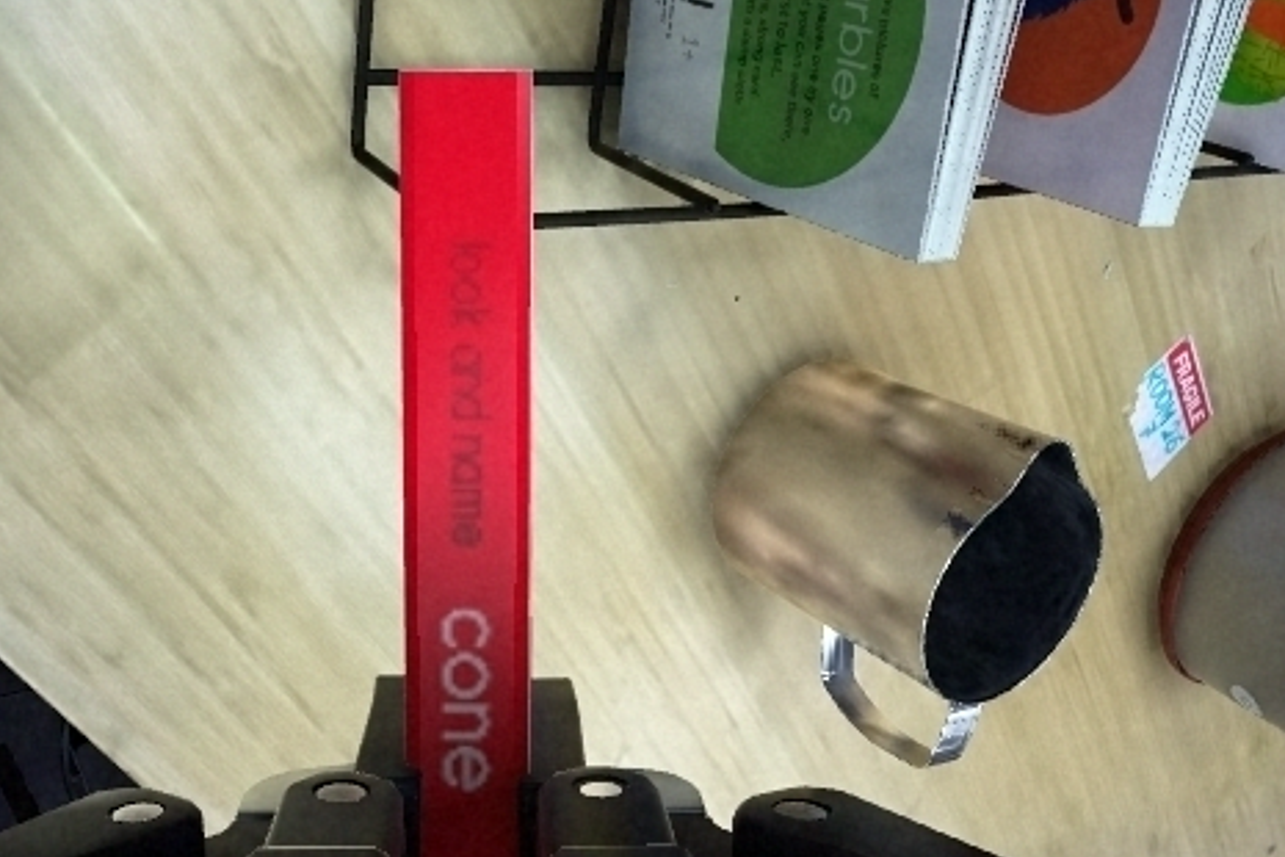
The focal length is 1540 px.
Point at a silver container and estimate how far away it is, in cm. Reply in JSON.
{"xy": [888, 543], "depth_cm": 40.6}
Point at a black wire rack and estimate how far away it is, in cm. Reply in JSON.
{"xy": [708, 205], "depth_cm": 34.7}
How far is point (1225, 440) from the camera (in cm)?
60.1
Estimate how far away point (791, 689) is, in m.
0.519
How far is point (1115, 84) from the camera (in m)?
0.347
